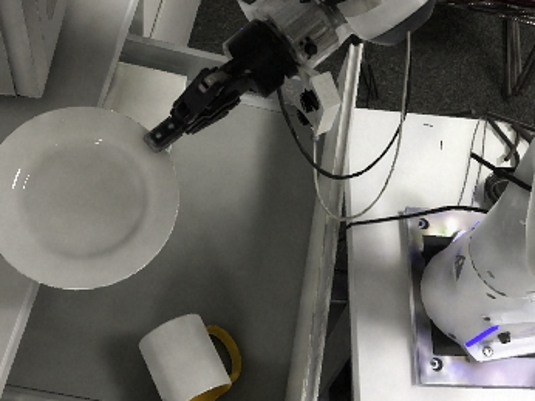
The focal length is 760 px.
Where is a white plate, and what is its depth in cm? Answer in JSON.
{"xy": [54, 198], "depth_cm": 76.1}
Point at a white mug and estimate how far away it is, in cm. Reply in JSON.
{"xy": [178, 344], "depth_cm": 90.5}
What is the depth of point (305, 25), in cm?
78.6
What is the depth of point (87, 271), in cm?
73.7
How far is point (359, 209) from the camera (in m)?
1.090
